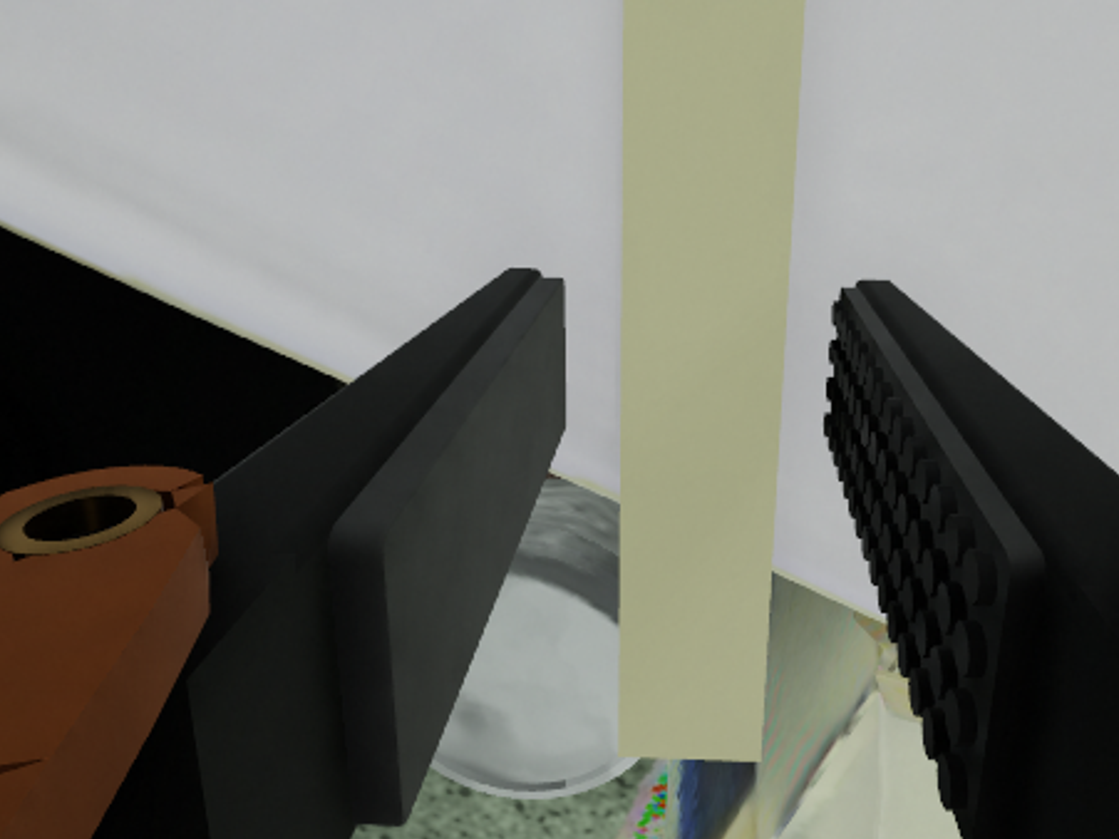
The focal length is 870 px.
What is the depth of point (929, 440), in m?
0.06
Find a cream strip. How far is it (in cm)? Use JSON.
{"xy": [718, 8], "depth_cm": 11.8}
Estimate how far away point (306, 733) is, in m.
0.04
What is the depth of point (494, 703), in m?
0.81
